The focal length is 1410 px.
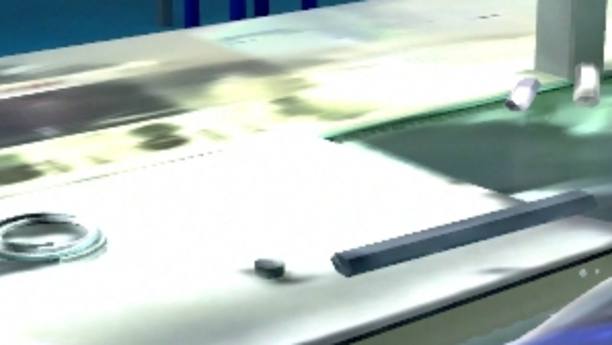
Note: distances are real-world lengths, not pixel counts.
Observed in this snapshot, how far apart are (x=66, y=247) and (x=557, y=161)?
35.9 centimetres

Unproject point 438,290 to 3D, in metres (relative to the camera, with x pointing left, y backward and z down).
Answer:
(-0.066, -0.717, 0.059)

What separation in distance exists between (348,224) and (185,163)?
15.1 cm

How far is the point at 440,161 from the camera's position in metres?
0.96

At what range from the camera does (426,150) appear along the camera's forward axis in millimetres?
978

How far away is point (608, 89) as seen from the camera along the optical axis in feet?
3.71

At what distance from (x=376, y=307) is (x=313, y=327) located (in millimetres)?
40

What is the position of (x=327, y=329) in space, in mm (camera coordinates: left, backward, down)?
(-10, -672, 74)

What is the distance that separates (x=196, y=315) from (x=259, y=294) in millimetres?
40

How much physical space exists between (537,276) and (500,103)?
0.37m

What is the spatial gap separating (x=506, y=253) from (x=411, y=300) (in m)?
0.09

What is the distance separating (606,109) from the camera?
1.07 m

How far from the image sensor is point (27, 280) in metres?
0.73

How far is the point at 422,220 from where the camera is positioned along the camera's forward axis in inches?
32.36

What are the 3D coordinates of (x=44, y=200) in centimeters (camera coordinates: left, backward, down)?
(15.9, -85.1, 1.7)

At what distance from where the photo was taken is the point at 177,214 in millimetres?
829

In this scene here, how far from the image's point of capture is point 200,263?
0.76 metres

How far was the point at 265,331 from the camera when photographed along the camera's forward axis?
2.207ft
